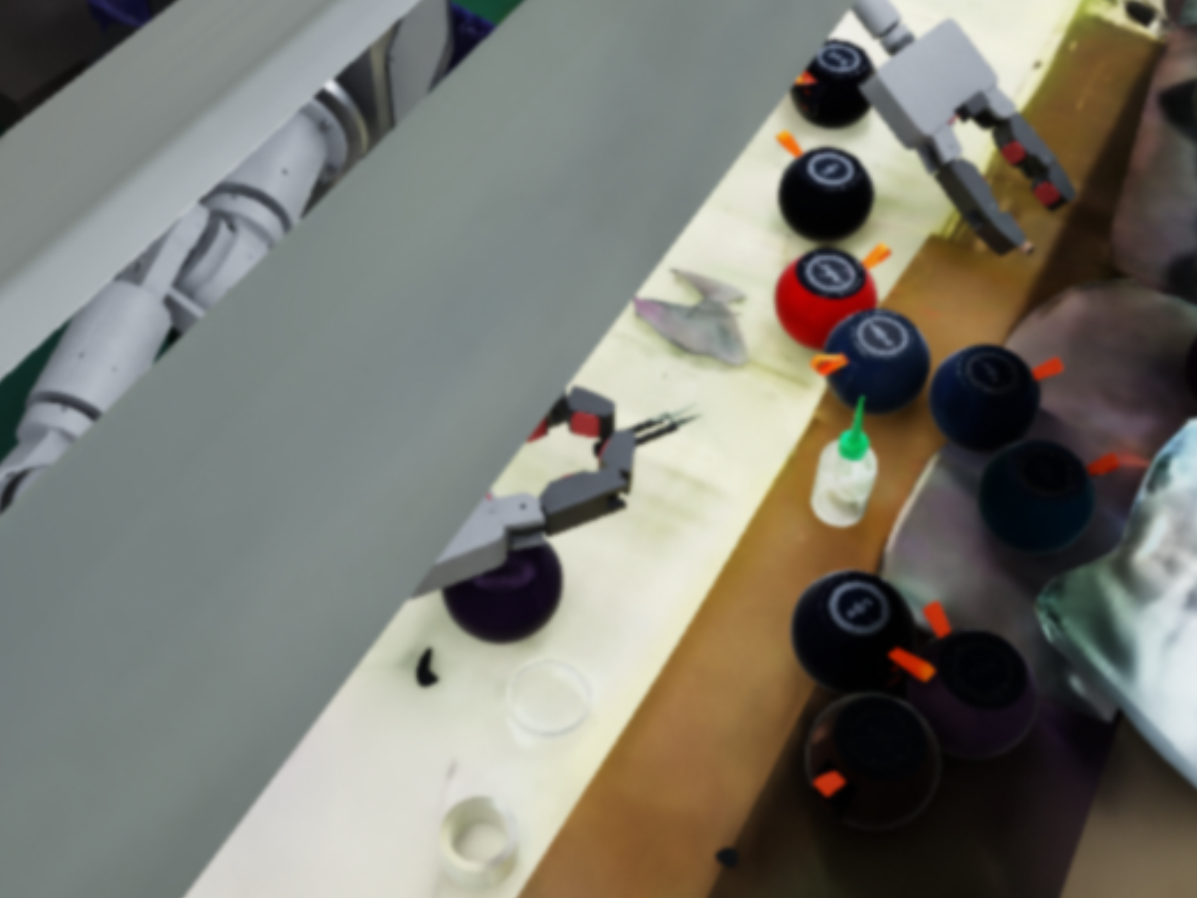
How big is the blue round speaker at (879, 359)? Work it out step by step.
Actual size: about 12.8 cm
Edge pixels: (833, 394), (918, 330)
Apparent size = sqrt((918 - 833)^2 + (394 - 330)^2) = 106 px
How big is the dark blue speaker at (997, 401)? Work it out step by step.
Actual size: about 12.7 cm
Edge pixels: (930, 388), (1037, 409)
Apparent size = sqrt((1037 - 930)^2 + (409 - 388)^2) = 109 px
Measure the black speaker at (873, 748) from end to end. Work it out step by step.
Actual size: about 12.9 cm
Edge pixels: (873, 693), (873, 828)
Apparent size = 828 - 693 = 135 px
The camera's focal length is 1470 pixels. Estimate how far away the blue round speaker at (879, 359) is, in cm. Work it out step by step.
Depth = focal length * actual size / apparent size = 1470 * 12.8 / 106 = 177.5 cm
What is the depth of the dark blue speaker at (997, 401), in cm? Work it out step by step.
Depth = focal length * actual size / apparent size = 1470 * 12.7 / 109 = 171.3 cm
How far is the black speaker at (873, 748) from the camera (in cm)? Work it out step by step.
Depth = focal length * actual size / apparent size = 1470 * 12.9 / 135 = 140.5 cm
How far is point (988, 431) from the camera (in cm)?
172.6
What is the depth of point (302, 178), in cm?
141.4
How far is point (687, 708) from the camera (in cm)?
154.2
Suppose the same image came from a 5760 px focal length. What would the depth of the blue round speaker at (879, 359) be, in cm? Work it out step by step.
Depth = focal length * actual size / apparent size = 5760 * 12.8 / 106 = 695.5 cm
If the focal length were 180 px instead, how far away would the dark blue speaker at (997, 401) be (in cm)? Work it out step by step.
Depth = focal length * actual size / apparent size = 180 * 12.7 / 109 = 21.0 cm
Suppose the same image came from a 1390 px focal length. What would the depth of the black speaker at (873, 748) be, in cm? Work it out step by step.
Depth = focal length * actual size / apparent size = 1390 * 12.9 / 135 = 132.8 cm
